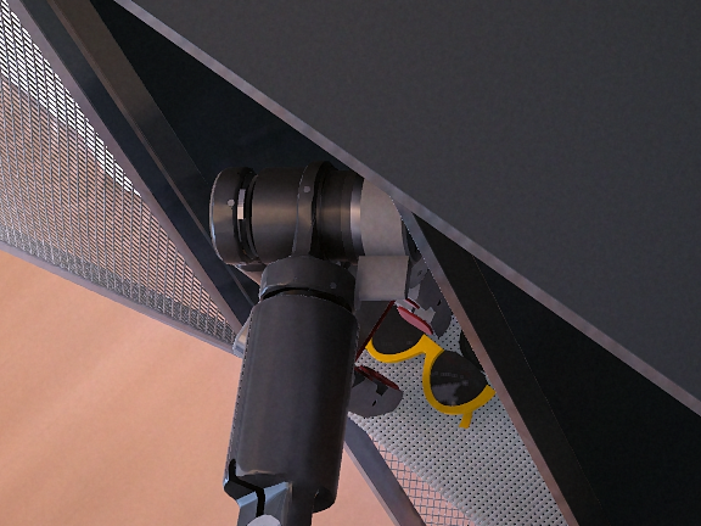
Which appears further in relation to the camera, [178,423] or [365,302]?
[178,423]

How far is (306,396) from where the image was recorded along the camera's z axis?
1.28 m

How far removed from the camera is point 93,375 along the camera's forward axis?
362.1 cm

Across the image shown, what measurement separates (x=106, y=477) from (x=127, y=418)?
107 mm

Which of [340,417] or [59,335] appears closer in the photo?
[340,417]

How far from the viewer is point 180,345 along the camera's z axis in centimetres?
359.5

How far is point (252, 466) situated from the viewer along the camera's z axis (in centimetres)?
126.4

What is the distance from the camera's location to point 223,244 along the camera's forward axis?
53.48 inches

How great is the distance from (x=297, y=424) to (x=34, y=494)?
7.582ft

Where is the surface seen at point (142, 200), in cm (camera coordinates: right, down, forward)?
(-15.5, -4.7, 168.1)

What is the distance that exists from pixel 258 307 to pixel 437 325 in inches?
17.60

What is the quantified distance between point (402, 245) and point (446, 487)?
43.4 cm

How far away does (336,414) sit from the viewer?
1290 millimetres

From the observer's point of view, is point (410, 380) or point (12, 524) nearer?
point (410, 380)

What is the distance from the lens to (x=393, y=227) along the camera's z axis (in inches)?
52.15

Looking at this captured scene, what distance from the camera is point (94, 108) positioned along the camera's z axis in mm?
1573

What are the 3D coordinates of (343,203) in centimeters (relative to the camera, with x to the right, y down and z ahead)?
(-0.4, -3.5, 133.3)
